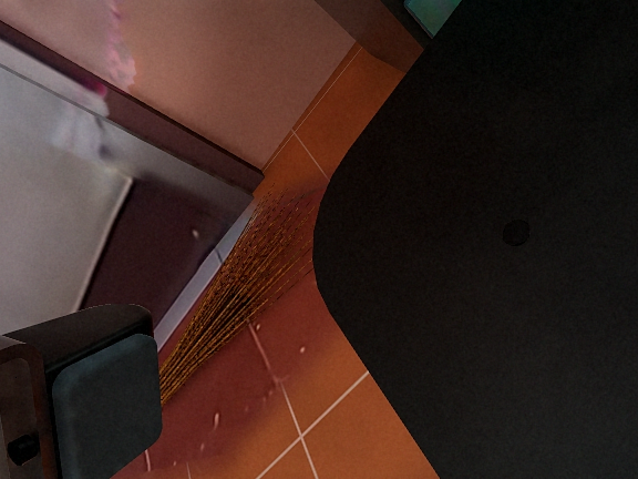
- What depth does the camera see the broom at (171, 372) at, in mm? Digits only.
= 1036
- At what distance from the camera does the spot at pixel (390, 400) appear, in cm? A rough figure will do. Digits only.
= 23
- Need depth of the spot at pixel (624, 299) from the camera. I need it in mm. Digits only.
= 172
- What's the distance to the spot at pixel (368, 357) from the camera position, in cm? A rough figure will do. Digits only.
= 24
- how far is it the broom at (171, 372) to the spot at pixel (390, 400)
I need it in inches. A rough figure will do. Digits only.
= 36
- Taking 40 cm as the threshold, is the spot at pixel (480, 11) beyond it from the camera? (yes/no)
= No.
